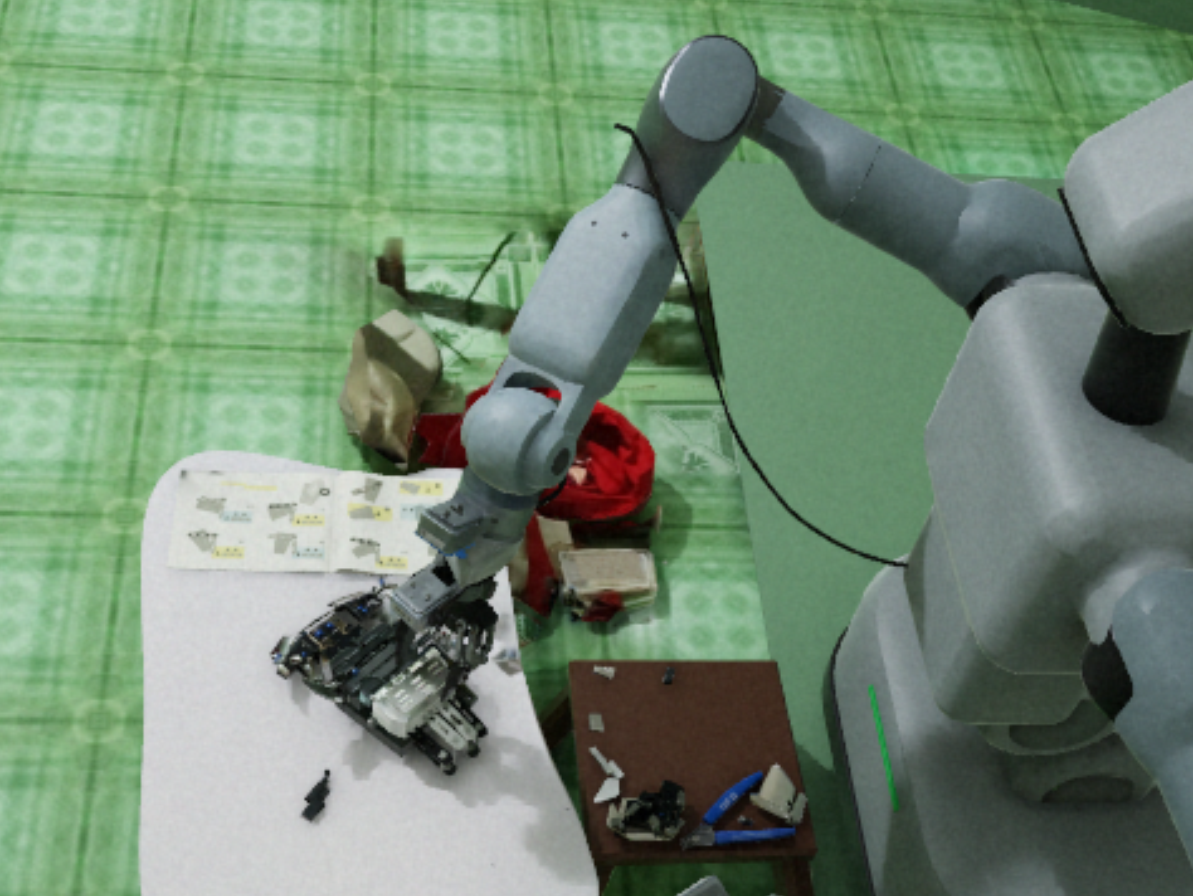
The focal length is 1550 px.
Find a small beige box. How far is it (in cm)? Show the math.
Position in the image: (620, 567)
Edge pixels: (558, 580), (656, 580)
Span in pixels = 656 - 558 = 98 px
Real span: about 13.1 cm
Depth = focal length * real span / span in pixels = 1550 * 13.1 / 98 = 207.2 cm
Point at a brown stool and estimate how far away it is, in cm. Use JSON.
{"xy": [733, 726], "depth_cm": 178.8}
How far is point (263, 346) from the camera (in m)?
2.271
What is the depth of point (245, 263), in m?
2.368
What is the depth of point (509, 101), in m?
2.674
